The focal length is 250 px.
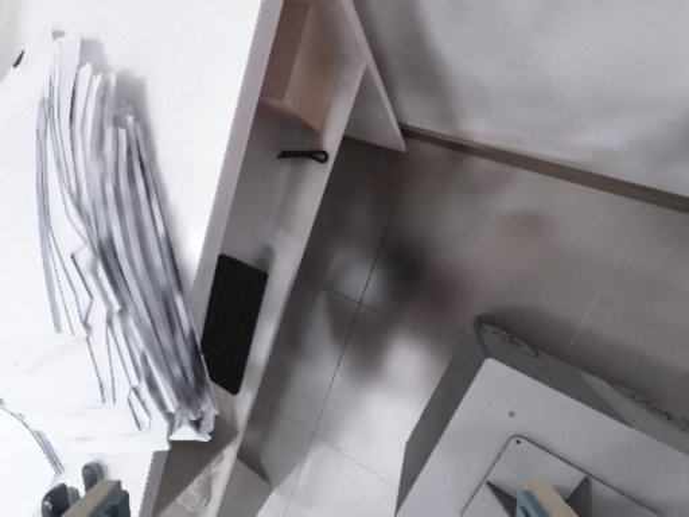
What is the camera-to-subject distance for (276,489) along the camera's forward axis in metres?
1.142

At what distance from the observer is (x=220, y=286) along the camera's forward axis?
50.5 centimetres

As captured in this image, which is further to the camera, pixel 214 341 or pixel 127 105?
pixel 214 341

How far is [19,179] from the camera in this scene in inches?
8.71

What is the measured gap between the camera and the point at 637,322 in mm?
667

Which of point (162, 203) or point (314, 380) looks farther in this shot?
point (314, 380)

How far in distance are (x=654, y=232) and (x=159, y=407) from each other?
1.041 m

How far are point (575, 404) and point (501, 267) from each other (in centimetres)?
37.8

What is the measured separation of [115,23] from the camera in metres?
0.250

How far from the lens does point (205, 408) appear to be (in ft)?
0.785

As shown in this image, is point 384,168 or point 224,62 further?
point 384,168

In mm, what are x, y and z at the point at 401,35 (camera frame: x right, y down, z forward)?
(87, -340, 389)

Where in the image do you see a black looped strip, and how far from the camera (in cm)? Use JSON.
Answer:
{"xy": [320, 152], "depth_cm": 41.5}

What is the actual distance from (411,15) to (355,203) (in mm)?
575

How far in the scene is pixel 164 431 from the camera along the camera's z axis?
206 mm

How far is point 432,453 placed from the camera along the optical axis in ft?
1.912

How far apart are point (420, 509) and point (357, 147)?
1.027m

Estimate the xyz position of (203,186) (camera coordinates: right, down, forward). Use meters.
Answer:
(-0.127, -0.065, 0.229)
